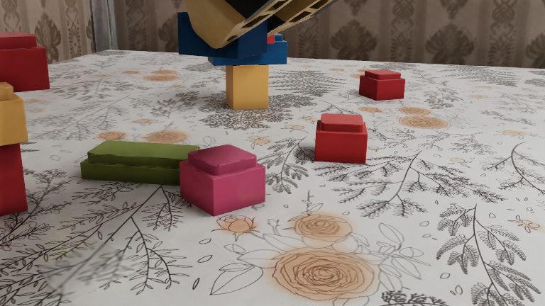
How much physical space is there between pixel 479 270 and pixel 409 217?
52mm

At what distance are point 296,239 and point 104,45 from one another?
733 millimetres

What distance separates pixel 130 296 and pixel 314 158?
180 mm

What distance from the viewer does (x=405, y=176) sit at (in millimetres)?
322

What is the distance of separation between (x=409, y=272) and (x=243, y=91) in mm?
287

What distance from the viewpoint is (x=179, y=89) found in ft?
1.833

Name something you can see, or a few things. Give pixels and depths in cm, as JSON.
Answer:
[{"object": "small orange toy brick", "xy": [241, 96], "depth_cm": 47.5}, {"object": "small pink toy brick", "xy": [228, 180], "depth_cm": 26.4}]

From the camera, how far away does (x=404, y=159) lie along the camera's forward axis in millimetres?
354

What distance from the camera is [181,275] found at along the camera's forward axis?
0.211m

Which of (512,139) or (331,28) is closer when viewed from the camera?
(512,139)

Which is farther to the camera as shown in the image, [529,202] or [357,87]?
[357,87]

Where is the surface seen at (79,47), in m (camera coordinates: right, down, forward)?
(-0.297, -0.162, 0.851)

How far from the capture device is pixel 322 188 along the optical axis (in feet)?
0.993

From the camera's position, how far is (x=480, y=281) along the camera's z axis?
0.211 meters

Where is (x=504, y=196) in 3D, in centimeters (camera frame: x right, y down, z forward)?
(12.3, 2.3, 29.5)

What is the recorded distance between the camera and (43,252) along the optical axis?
0.227m

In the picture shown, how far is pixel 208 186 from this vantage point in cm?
26.2

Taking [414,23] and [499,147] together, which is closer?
[499,147]
